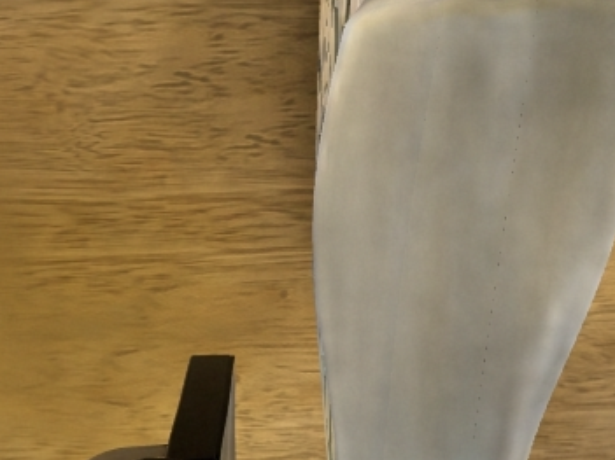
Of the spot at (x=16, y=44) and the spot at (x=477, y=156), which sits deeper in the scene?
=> The spot at (x=16, y=44).
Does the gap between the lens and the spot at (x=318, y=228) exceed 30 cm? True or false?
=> False.
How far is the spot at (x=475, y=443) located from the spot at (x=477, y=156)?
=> 6.4 cm.
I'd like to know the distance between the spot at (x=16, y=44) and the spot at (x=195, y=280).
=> 11.4 cm.
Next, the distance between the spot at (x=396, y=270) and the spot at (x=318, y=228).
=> 1.7 cm.
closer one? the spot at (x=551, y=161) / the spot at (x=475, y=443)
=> The spot at (x=551, y=161).
